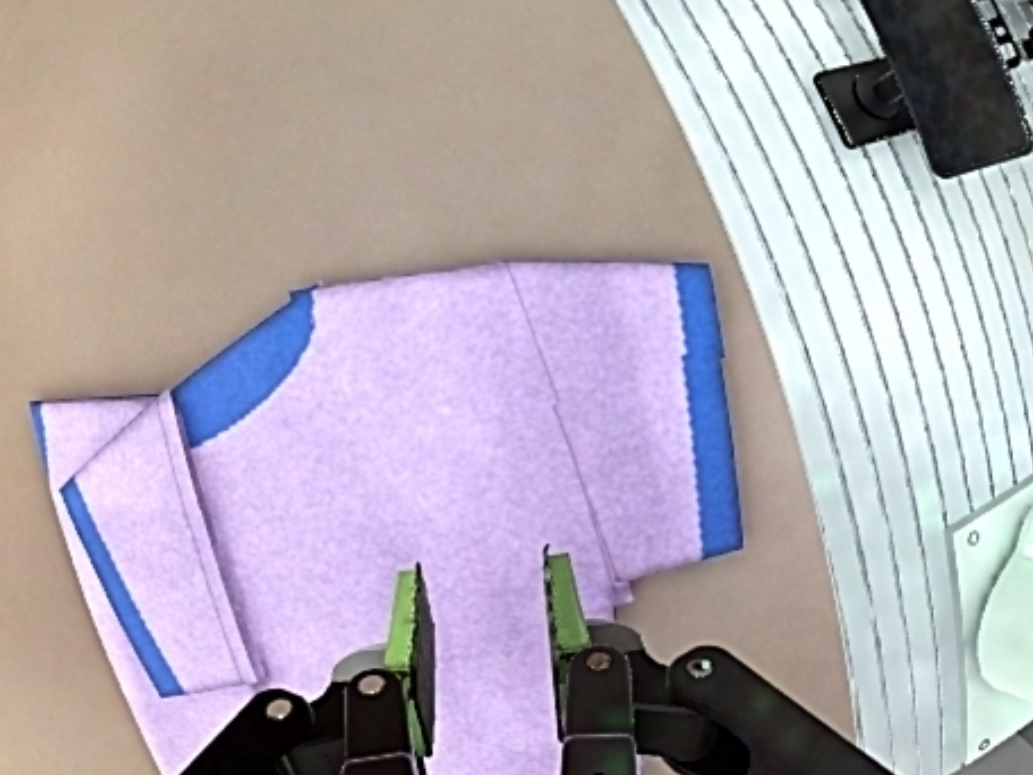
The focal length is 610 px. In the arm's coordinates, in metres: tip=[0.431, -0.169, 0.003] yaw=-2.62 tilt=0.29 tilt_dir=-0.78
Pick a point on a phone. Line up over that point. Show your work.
Phone: at (970, 91)
Going straight down, the gripper lands at: (498, 523)
Error right in the image ≈ 0.288 m
Error up in the image ≈ 0.191 m
Image right, in the arm's axes = (cos(yaw), sin(yaw)) = (cos(-2.62), sin(-2.62)) = (-0.867, -0.498)
Image up, in the arm's axes = (-sin(yaw), cos(yaw)) = (0.498, -0.867)
Move = error right × image right + error up × image up = 0.288 × (-0.867, -0.498) + 0.191 × (0.498, -0.867) = (-0.155, -0.309) m
Target = tip + move = (0.431, -0.169) + (-0.155, -0.309) = (0.276, -0.478) m
Length of the move = √((-0.155)² + (-0.309)²) = 0.346 m
Lined up before moving (within 0.02 m)? 0.346 ≥ 0.02, so no
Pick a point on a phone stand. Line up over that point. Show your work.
Phone stand: at (868, 87)
Going straight down, the gripper lands at: (498, 523)
Error right in the image ≈ 0.268 m
Error up in the image ≈ 0.222 m
Image right, in the arm's axes = (cos(yaw), sin(yaw)) = (cos(-2.62), sin(-2.62)) = (-0.867, -0.498)
Image up, in the arm's axes = (-sin(yaw), cos(yaw)) = (0.498, -0.867)
Move = error right × image right + error up × image up = 0.268 × (-0.867, -0.498) + 0.222 × (0.498, -0.867) = (-0.122, -0.326) m
Target = tip + move = (0.431, -0.169) + (-0.122, -0.326) = (0.309, -0.495) m
Length of the move = √((-0.122)² + (-0.326)²) = 0.348 m
Lined up before moving (within 0.02 m)? 0.348 ≥ 0.02, so no
